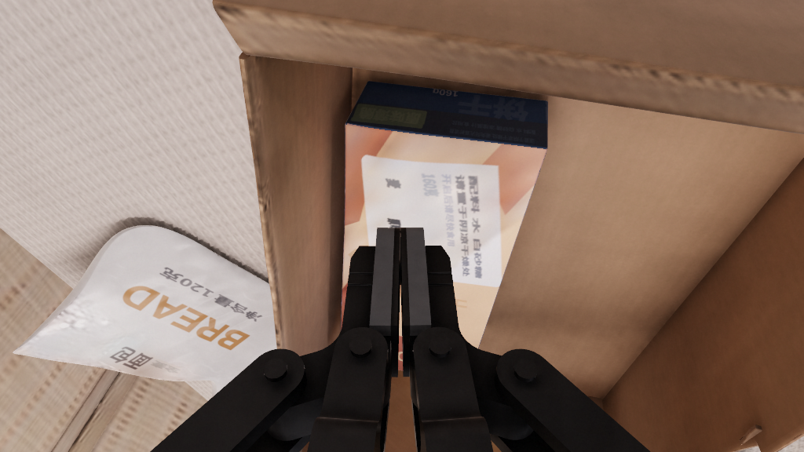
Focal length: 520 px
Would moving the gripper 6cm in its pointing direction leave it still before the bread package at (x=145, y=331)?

Yes

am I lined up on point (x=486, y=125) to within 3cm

No

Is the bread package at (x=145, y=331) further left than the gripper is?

Yes

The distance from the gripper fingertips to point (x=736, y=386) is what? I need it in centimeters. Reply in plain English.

The straight-line distance between the gripper tips and point (x=736, y=386) is 23.4cm.

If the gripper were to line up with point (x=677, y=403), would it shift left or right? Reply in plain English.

Relative to my fingers, point (x=677, y=403) is on my right.

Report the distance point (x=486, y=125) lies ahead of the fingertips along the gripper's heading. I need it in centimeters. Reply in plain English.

For the fingertips to be even with point (x=486, y=125), the arm must advance 11.1cm.

